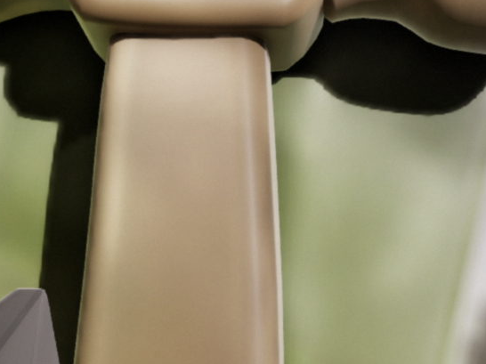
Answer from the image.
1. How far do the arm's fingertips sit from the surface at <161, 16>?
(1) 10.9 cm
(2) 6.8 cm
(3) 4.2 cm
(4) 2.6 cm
(2)
